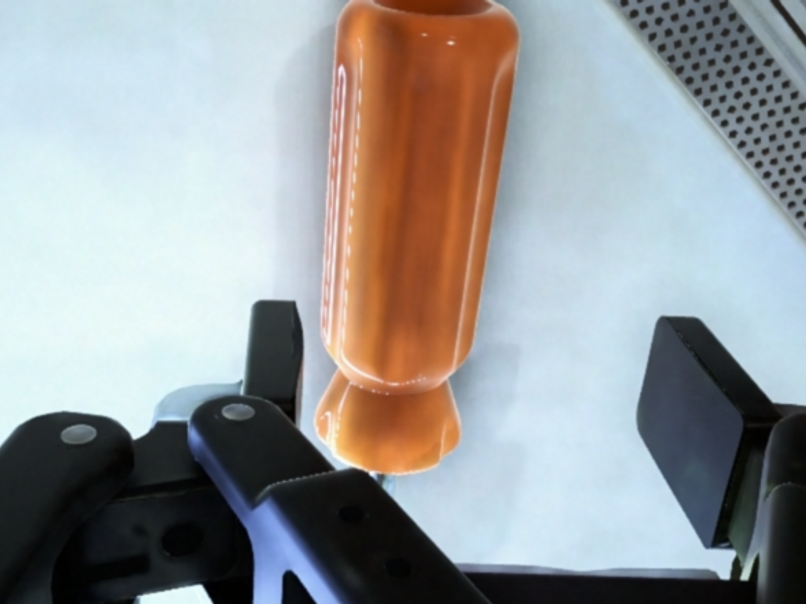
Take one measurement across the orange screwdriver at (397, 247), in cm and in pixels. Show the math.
Actual size ≈ 3.0 cm
Endpoints: (325, 243), (487, 252)
Apparent size = √((487 - 325)² + (252 - 243)²) = 162 px
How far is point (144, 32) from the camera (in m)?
0.187
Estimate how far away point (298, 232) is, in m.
0.205
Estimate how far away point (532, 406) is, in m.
0.220
